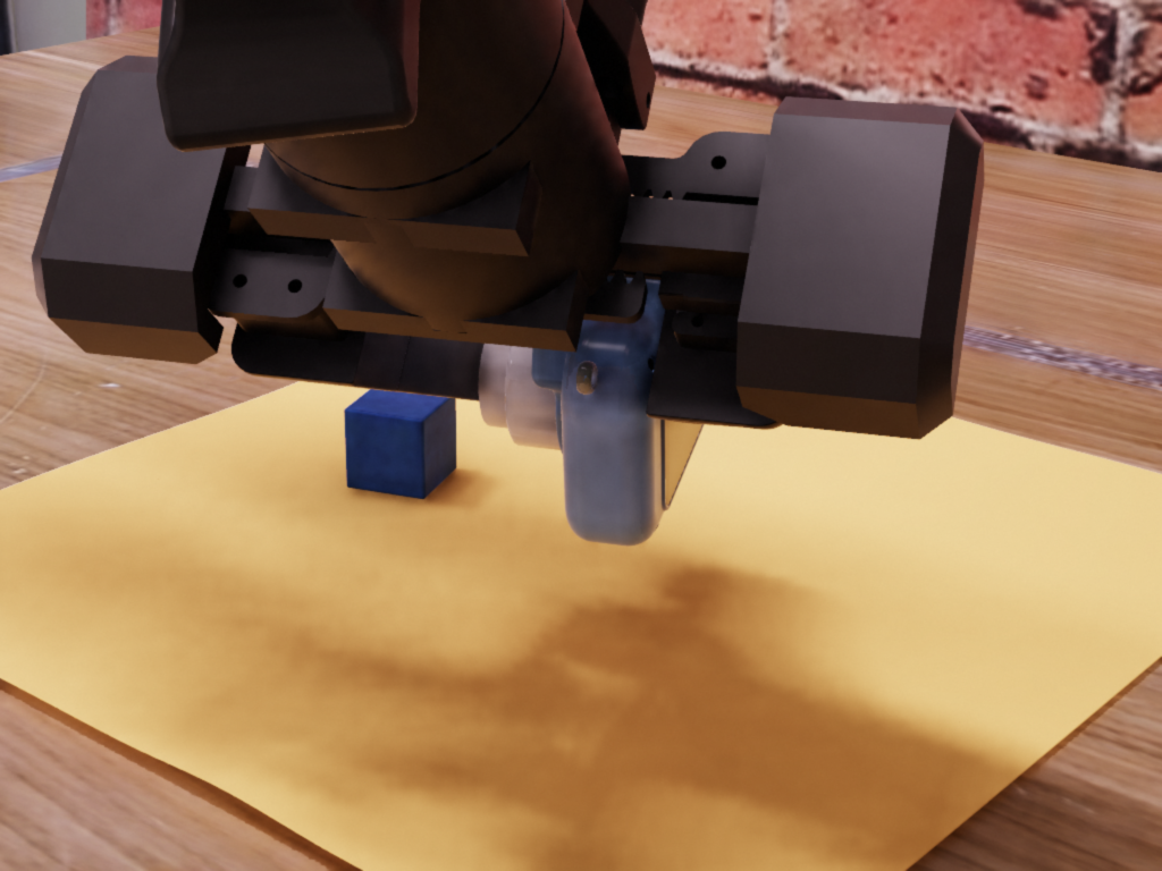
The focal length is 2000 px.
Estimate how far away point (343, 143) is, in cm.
31.2
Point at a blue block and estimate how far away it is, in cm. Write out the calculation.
Pixel: (413, 426)
Opposite edges: (345, 438), (456, 450)
Span in pixels = √((456 - 345)² + (450 - 438)²) = 112 px
True span ≈ 3.5 cm
Depth = focal length × true span / span in pixels = 2000 × 3.5 / 112 = 62.5 cm
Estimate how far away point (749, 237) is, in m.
0.38
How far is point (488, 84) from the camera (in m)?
0.31
